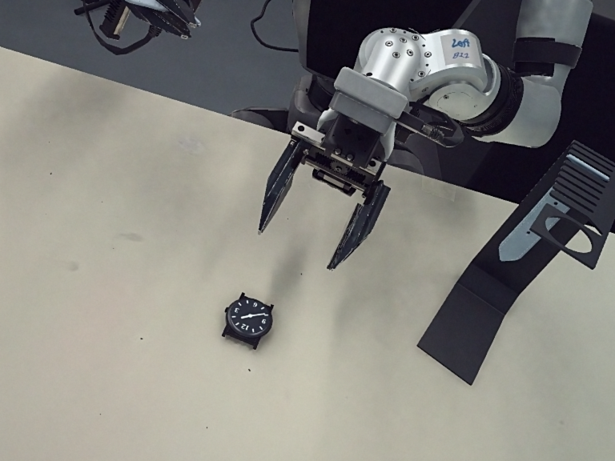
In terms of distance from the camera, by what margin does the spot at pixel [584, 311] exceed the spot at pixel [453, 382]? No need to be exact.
11 cm

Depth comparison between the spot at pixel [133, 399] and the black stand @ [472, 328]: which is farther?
the black stand @ [472, 328]

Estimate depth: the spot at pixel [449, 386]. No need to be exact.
42 cm

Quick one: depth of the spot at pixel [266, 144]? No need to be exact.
57 cm

